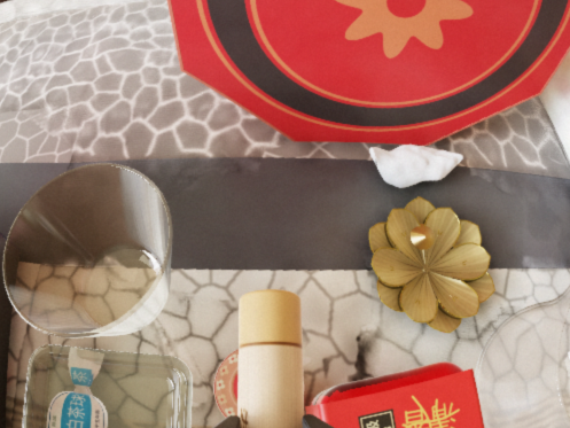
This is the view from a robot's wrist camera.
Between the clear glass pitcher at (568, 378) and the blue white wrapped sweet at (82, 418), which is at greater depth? The clear glass pitcher.
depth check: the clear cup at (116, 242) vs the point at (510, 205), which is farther The point at (510, 205).
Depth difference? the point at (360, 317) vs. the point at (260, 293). 5.7 inches.
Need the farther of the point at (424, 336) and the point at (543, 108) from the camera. The point at (543, 108).
